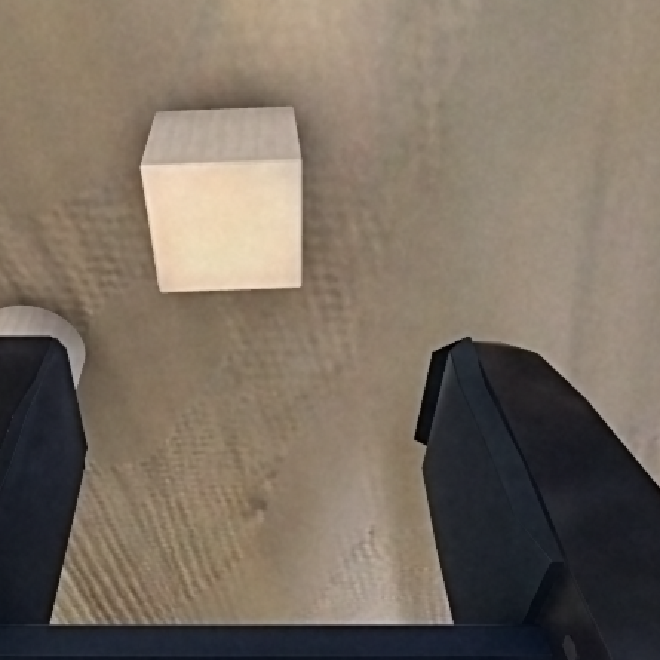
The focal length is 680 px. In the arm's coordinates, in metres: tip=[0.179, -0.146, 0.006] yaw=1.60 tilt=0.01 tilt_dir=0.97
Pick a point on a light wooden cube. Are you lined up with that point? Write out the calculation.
Light wooden cube: at (229, 171)
Going straight down, the gripper lands at: (250, 232)
Gap right in the picture ≈ -0.004 m
Gap up in the picture ≈ 0.013 m
Picture right, in the arm's axes = (cos(yaw), sin(yaw)) = (cos(1.60), sin(1.60)) = (-0.029, 1.000)
Picture up, in the arm's axes = (-sin(yaw), cos(yaw)) = (-1.000, -0.029)
Move = gap right × picture right + gap up × picture up = -0.004 × (-0.029, 1.000) + 0.013 × (-1.000, -0.029) = (-0.013, -0.004) m
New position = tip + move = (0.179, -0.146) + (-0.013, -0.004) = (0.166, -0.150) m
Length of the move = √((-0.013)² + (-0.004)²) = 0.014 m
Lined up (within 0.02 m)? 0.014 < 0.02, so yes
